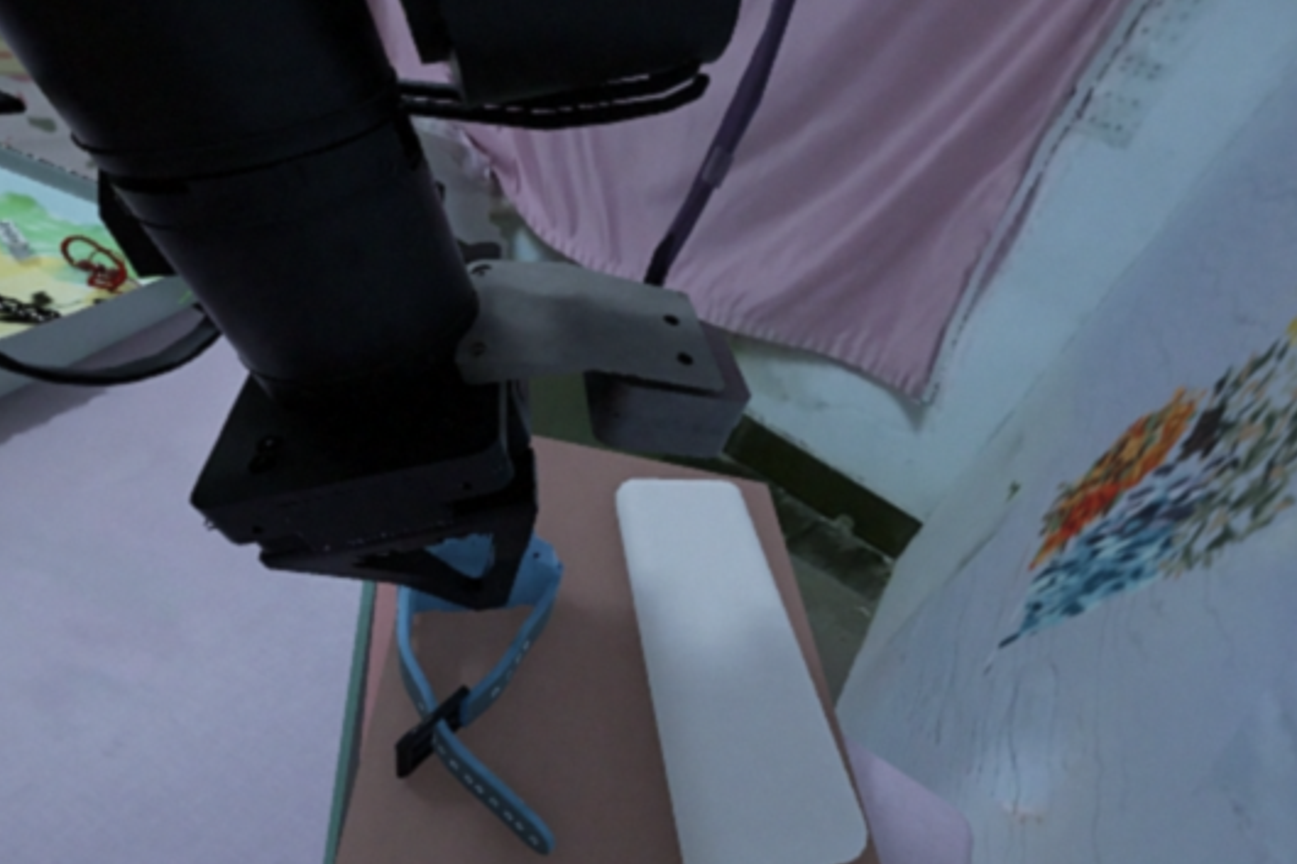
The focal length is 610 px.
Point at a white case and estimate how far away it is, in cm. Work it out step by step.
Pixel: (718, 630)
Edge pixels: (651, 693), (802, 655)
Size in pixels = √((802 - 651)² + (693 - 655)²) = 156 px
True size ≈ 6.8 cm
Depth = focal length × true size / size in pixels = 610 × 6.8 / 156 = 26.6 cm
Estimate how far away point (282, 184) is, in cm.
11.0
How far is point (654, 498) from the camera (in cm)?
30.4
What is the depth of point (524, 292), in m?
0.17
